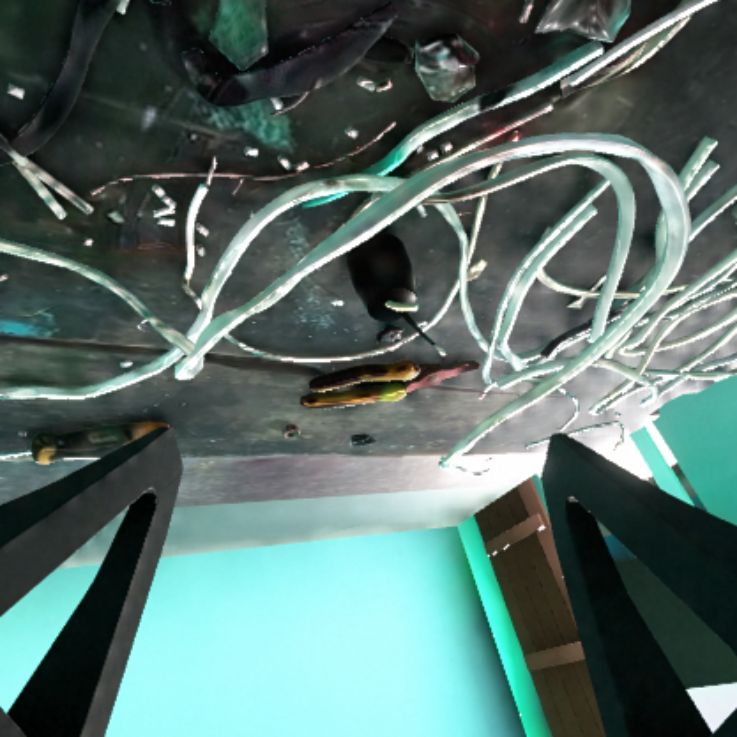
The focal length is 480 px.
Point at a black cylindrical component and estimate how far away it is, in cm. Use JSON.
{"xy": [382, 288], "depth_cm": 28.7}
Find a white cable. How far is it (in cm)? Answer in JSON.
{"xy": [410, 193], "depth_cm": 13.9}
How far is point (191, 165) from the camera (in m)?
0.245
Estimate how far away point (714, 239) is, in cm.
38.7
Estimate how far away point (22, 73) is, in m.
0.198
